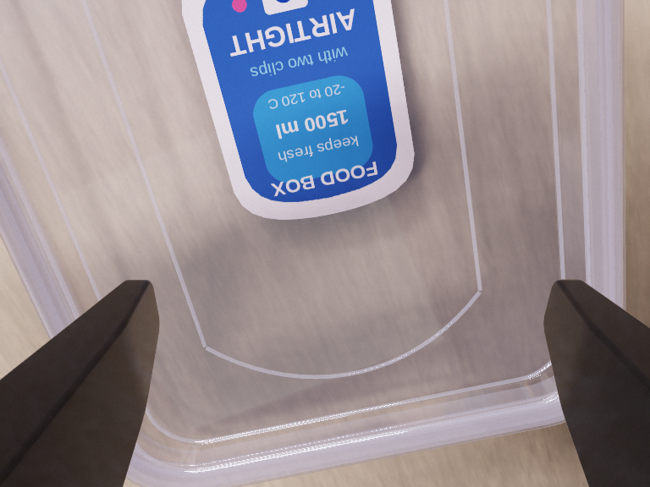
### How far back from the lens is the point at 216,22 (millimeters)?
127 millimeters

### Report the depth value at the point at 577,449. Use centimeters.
9.6 centimeters

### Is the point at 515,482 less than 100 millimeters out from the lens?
no

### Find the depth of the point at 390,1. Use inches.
5.0 inches

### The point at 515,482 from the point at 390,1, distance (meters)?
0.150 meters

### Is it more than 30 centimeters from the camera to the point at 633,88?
no

